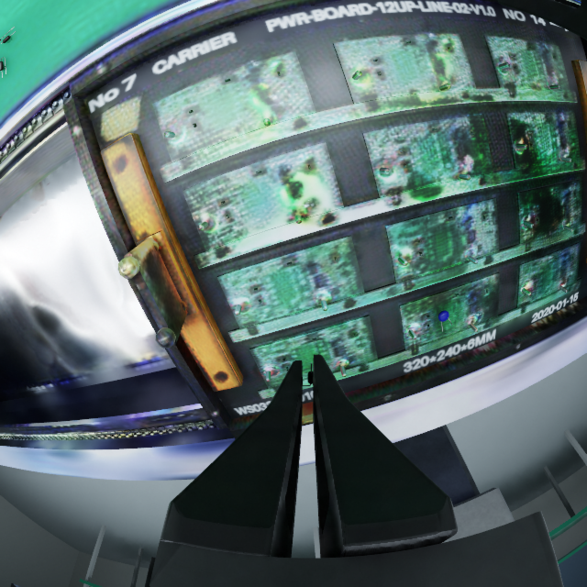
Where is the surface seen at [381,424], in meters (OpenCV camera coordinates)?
(0.061, 0.090, 0.188)

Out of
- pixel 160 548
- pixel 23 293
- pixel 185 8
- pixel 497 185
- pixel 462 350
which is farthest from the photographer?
pixel 23 293

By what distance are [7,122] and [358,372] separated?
0.860 ft

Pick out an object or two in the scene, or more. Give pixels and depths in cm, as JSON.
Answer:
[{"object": "black board rack", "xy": [166, 236], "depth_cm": 12.7}, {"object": "green circuit boards", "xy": [544, 281], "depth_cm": 15.1}]

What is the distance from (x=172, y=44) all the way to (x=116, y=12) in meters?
0.043

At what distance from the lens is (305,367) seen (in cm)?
16.8

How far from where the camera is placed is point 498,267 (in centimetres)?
14.7

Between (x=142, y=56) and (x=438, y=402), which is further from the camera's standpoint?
(x=438, y=402)

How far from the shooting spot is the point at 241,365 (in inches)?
6.61

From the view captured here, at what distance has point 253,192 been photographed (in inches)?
4.98

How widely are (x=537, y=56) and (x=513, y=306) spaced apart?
6.30 inches

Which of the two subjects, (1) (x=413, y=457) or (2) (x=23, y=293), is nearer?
(2) (x=23, y=293)

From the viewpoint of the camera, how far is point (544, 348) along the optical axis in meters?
0.171

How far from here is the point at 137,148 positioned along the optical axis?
0.109 meters

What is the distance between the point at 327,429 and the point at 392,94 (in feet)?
0.437

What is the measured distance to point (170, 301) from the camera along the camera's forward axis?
12.3 cm

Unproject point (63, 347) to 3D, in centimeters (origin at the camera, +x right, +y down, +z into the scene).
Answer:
(-28.6, 6.7, 29.2)

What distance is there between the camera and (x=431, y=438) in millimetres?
399
